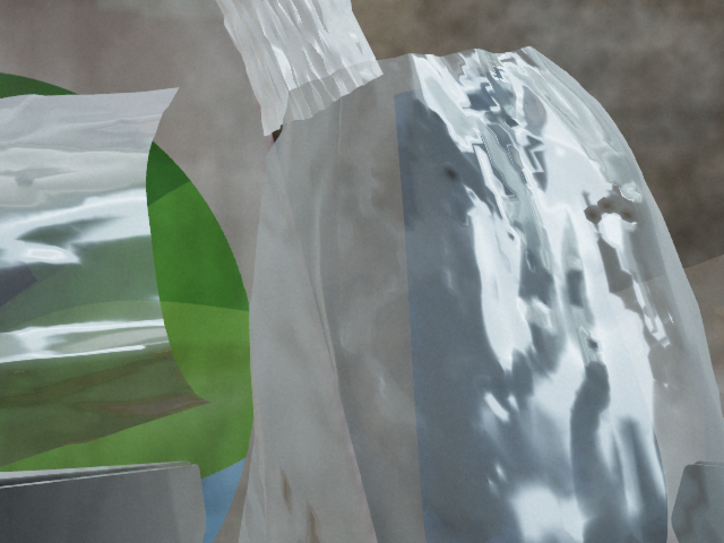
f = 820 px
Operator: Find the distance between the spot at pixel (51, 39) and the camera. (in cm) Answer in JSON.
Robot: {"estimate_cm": 17.1}
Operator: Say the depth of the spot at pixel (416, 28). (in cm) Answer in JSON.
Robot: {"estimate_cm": 17.3}
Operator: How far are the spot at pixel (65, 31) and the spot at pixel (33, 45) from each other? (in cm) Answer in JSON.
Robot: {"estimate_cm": 0.7}
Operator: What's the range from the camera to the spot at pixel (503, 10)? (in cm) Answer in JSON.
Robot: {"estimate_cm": 17.3}
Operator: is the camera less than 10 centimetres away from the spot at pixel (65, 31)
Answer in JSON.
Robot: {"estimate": false}
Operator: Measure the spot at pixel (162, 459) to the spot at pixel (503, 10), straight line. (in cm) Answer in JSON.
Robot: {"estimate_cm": 11.5}
